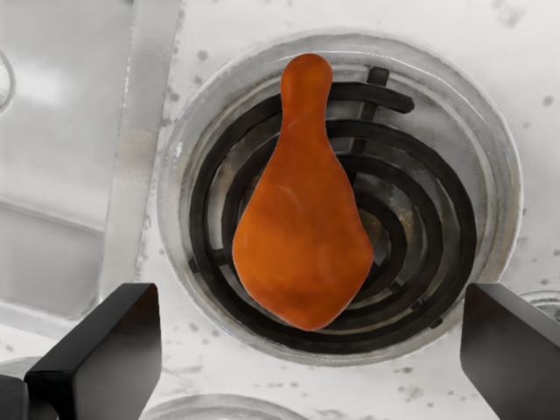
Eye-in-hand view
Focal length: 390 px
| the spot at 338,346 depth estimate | 151 mm. |
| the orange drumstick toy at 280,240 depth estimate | 109 mm. |
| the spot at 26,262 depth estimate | 200 mm. |
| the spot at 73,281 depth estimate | 197 mm. |
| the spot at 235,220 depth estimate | 136 mm. |
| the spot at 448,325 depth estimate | 150 mm. |
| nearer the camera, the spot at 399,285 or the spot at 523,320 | The spot at 523,320. |
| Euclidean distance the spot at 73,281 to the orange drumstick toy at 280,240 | 140 mm. |
